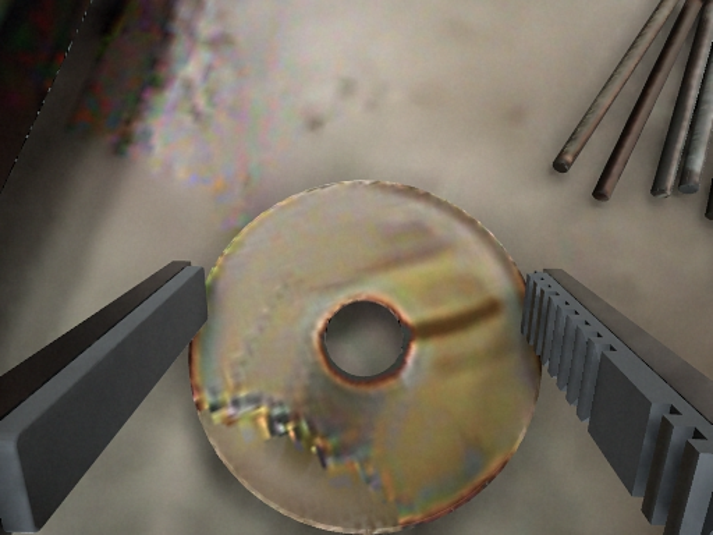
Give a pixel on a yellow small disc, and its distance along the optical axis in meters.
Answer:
(460, 411), 0.094 meters

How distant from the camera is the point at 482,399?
0.311 ft

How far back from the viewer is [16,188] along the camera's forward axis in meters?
0.131

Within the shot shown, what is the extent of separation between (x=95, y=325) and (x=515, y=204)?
0.323 feet

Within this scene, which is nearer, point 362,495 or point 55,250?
point 362,495

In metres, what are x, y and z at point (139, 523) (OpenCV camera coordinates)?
(-0.048, 0.057, 0.110)

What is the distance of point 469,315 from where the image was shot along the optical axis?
10.0 cm

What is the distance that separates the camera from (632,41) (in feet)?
0.447

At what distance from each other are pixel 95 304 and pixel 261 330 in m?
0.051

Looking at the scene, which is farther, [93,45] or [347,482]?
[93,45]

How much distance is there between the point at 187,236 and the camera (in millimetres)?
126

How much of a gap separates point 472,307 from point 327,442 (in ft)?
0.127

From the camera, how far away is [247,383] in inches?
3.80

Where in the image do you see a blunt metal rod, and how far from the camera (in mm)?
(694,63), 129 mm

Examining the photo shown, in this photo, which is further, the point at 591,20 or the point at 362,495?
the point at 591,20

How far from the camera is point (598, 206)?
0.409ft

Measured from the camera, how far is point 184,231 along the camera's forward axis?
12.6cm

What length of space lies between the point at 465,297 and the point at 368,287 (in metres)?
0.020

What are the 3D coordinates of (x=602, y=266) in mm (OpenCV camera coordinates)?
(60, 0, 121)
